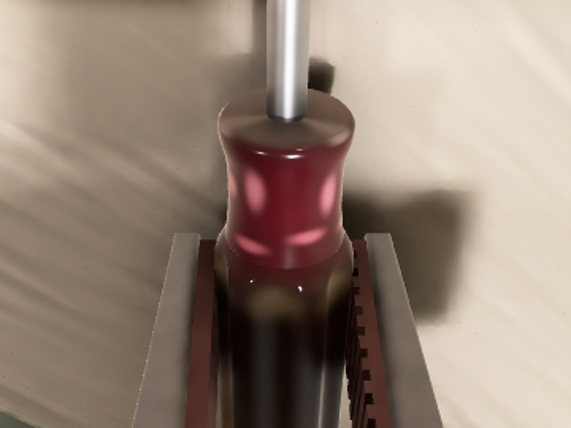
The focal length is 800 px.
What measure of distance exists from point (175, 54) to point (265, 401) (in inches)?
2.33

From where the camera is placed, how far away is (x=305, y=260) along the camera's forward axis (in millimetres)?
120

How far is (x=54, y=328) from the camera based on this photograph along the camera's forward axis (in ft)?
0.53

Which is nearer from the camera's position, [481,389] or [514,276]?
[514,276]

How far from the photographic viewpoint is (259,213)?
0.12 metres

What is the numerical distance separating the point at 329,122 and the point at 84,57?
0.135 feet

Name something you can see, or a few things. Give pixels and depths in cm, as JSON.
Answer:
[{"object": "screwdriver", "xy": [283, 252], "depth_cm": 11.8}]

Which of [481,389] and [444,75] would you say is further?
[481,389]

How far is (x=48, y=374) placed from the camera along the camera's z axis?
0.17m

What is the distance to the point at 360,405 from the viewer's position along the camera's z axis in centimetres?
11.8

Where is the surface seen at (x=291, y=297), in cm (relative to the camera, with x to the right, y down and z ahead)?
(0.1, 1.3, 12.1)

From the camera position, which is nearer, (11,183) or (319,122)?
(319,122)

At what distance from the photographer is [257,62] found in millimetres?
126

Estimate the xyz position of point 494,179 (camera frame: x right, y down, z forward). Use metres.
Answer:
(0.036, -0.006, 0.142)

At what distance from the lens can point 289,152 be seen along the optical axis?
0.11 meters

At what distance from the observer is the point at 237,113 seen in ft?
0.38
